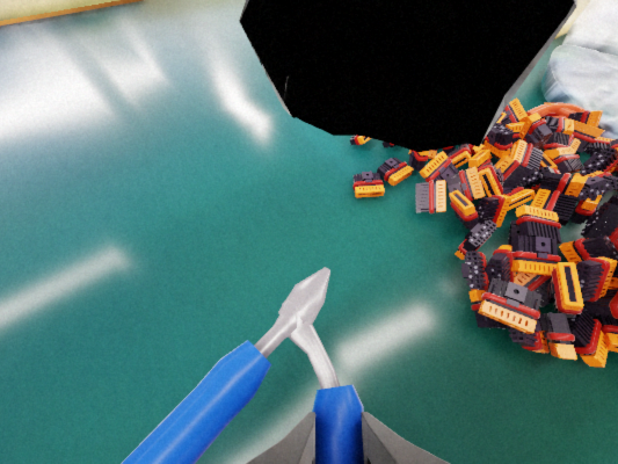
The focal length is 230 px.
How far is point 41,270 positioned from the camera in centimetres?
26.2

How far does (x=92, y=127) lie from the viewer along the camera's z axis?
15.92 inches

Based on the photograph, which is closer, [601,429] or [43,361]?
[601,429]

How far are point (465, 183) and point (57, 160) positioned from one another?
1.760ft

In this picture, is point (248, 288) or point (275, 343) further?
point (248, 288)

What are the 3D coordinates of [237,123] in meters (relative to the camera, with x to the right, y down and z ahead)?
(-0.108, -0.171, 0.382)

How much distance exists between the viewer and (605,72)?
12.25 inches

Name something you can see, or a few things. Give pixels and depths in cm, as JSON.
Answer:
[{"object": "loose connector", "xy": [399, 169], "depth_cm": 28.4}]

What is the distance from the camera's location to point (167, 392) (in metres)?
0.19

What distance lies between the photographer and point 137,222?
287 mm

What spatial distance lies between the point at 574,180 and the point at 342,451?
293 mm

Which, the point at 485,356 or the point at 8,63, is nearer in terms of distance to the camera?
the point at 485,356

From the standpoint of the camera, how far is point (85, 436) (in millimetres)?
181

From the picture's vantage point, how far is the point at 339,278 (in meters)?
0.23

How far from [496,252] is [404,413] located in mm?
150

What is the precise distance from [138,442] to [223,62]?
1.990 ft

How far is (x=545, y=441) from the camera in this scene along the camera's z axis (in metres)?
0.15

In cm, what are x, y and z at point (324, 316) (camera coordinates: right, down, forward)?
(1.6, 7.5, 20.8)
